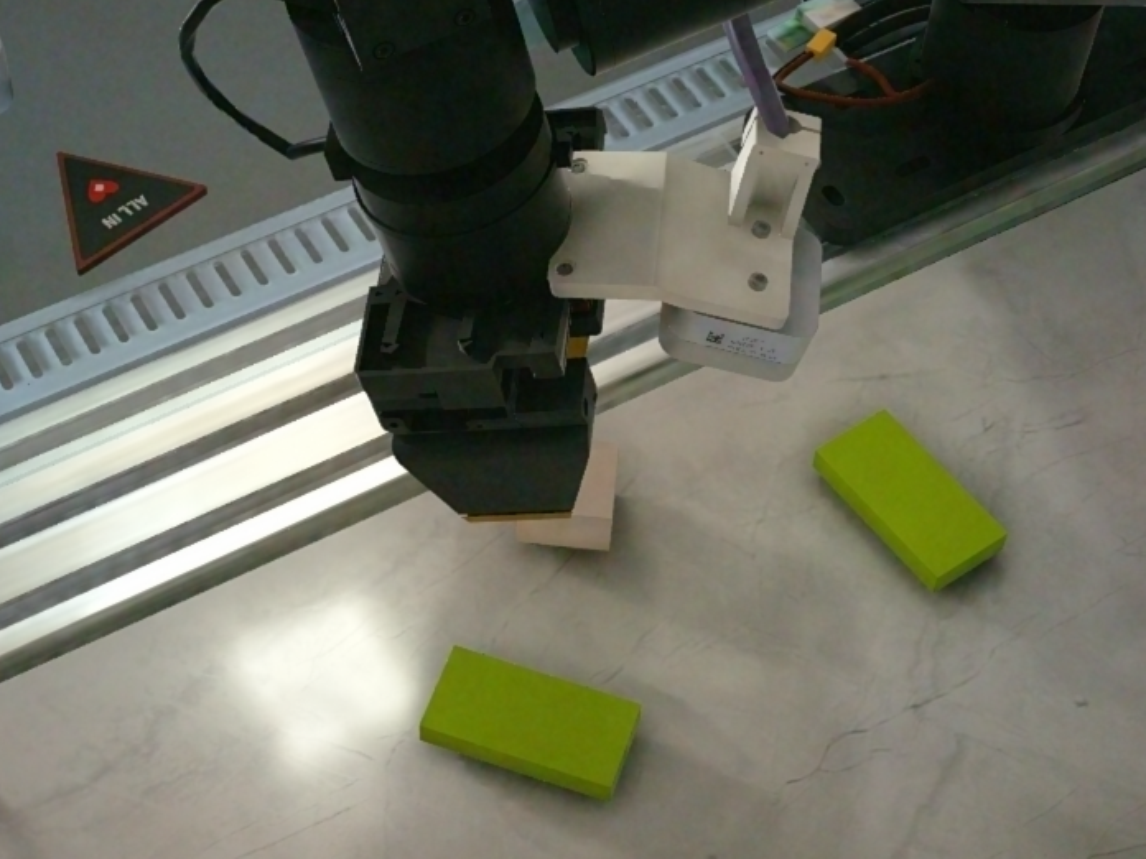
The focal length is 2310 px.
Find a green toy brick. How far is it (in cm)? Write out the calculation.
Location: (911, 482)
Opposite edges: (841, 433), (974, 566)
Size in pixels = sqrt((974 - 841)^2 + (566 - 433)^2) = 188 px
Physical size: about 6.5 cm
Depth = focal length * physical size / size in pixels = 2310 * 6.5 / 188 = 79.9 cm
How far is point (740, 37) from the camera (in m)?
0.661
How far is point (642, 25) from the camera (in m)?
0.607
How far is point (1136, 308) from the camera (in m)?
0.854
